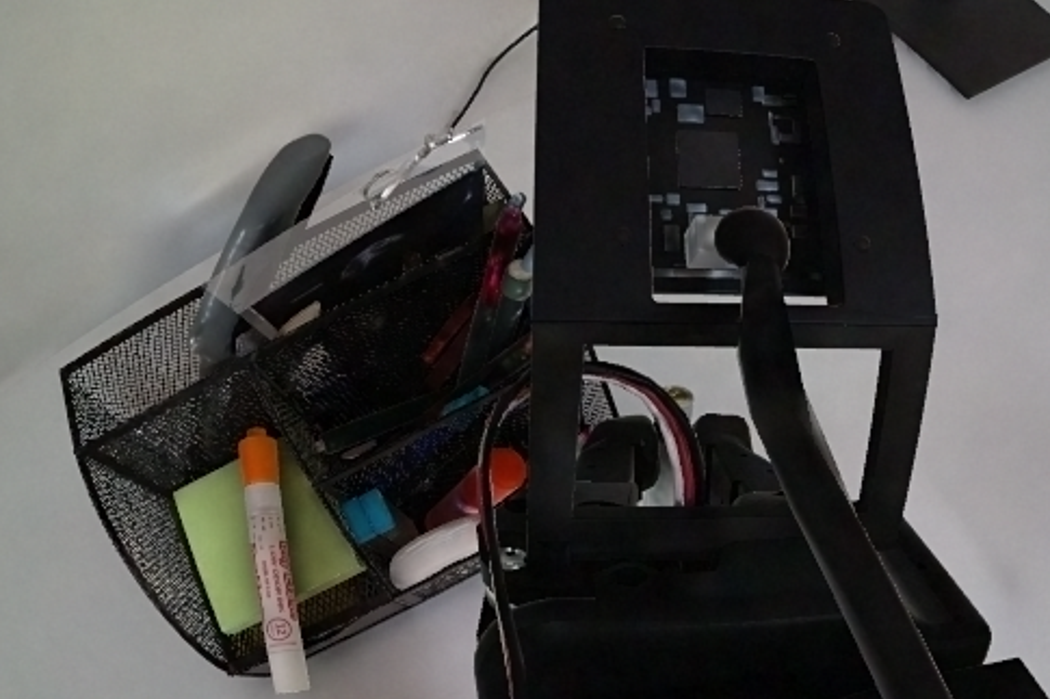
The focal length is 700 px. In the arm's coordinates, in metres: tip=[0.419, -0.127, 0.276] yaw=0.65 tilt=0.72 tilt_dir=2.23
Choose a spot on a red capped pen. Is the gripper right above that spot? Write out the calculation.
Red capped pen: at (479, 336)
Going straight down, the gripper lands at: (605, 550)
Offset right in the image ~ -0.055 m
Offset up in the image ~ 0.075 m
Image right, in the arm's axes = (cos(yaw), sin(yaw)) = (cos(0.65), sin(0.65)) = (0.796, 0.605)
Image up, in the arm's axes = (-sin(yaw), cos(yaw)) = (-0.605, 0.796)
Move = offset right * image right + offset up * image up = -0.055 * (0.796, 0.605) + 0.075 * (-0.605, 0.796) = (-0.089, 0.026) m
New position = tip + move = (0.419, -0.127) + (-0.089, 0.026) = (0.330, -0.101) m
Distance to move = sqrt((-0.089)**2 + 0.026**2) = 0.093 m
Lined up (within 0.02 m)? 0.093 >= 0.02, so no
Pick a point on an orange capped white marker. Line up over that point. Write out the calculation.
Orange capped white marker: at (282, 607)
Going straight down, the gripper lands at: (605, 550)
Offset right in the image ~ -0.136 m
Offset up in the image ~ -0.041 m
Image right, in the arm's axes = (cos(yaw), sin(yaw)) = (cos(0.65), sin(0.65)) = (0.796, 0.605)
Image up, in the arm's axes = (-sin(yaw), cos(yaw)) = (-0.605, 0.796)
Move = offset right * image right + offset up * image up = -0.136 * (0.796, 0.605) + (-0.041) * (-0.605, 0.796) = (-0.083, -0.115) m
New position = tip + move = (0.419, -0.127) + (-0.083, -0.115) = (0.336, -0.242) m
Distance to move = sqrt((-0.083)**2 + (-0.115)**2) = 0.142 m
Lined up before the move (within 0.02 m)? 0.142 >= 0.02, so no
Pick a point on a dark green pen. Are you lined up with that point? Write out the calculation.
Dark green pen: at (338, 442)
Going straight down, the gripper lands at: (605, 550)
Offset right in the image ~ -0.120 m
Offset up in the image ~ 0.035 m
Image right, in the arm's axes = (cos(yaw), sin(yaw)) = (cos(0.65), sin(0.65)) = (0.796, 0.605)
Image up, in the arm's axes = (-sin(yaw), cos(yaw)) = (-0.605, 0.796)
Move = offset right * image right + offset up * image up = -0.120 * (0.796, 0.605) + 0.035 * (-0.605, 0.796) = (-0.117, -0.045) m
New position = tip + move = (0.419, -0.127) + (-0.117, -0.045) = (0.302, -0.172) m
Distance to move = sqrt((-0.117)**2 + (-0.045)**2) = 0.125 m
Lined up (within 0.02 m)? 0.125 >= 0.02, so no
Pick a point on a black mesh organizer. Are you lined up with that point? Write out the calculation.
Black mesh organizer: at (105, 462)
Going straight down, the gripper lands at: (605, 550)
Offset right in the image ~ -0.218 m
Offset up in the image ~ 0.009 m
Image right, in the arm's axes = (cos(yaw), sin(yaw)) = (cos(0.65), sin(0.65)) = (0.796, 0.605)
Image up, in the arm's axes = (-sin(yaw), cos(yaw)) = (-0.605, 0.796)
Move = offset right * image right + offset up * image up = -0.218 * (0.796, 0.605) + 0.009 * (-0.605, 0.796) = (-0.179, -0.125) m
New position = tip + move = (0.419, -0.127) + (-0.179, -0.125) = (0.240, -0.252) m
Distance to move = sqrt((-0.179)**2 + (-0.125)**2) = 0.218 m
Lined up (within 0.02 m)? 0.218 >= 0.02, so no
